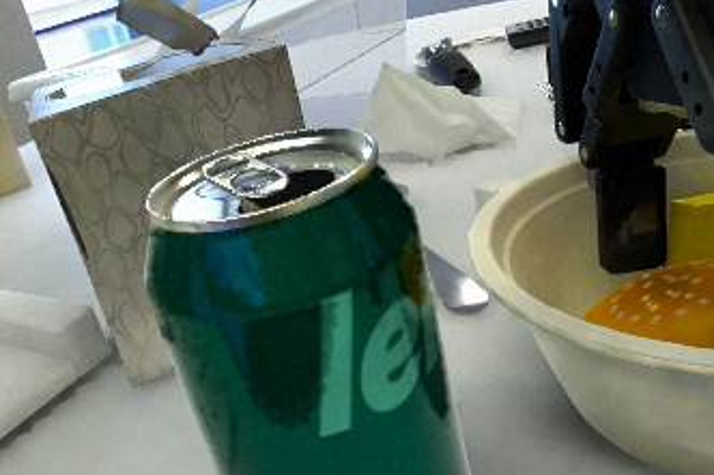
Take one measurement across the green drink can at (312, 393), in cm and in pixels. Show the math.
Real size: about 5.9 cm
Endpoints: (200, 437), (442, 344)
Size in pixels = sqrt((442 - 200)^2 + (437 - 344)^2) = 259 px
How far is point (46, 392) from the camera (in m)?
0.306
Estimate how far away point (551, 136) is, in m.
0.459
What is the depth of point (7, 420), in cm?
29.2
